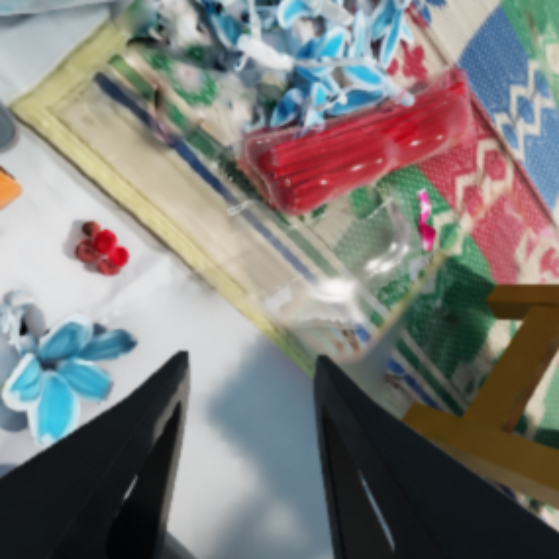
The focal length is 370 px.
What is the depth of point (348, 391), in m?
0.088
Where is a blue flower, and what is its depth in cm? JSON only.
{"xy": [51, 389], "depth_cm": 27.2}
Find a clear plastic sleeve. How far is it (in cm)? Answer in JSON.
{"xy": [346, 255], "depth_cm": 40.2}
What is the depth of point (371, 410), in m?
0.078
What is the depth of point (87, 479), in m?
0.055
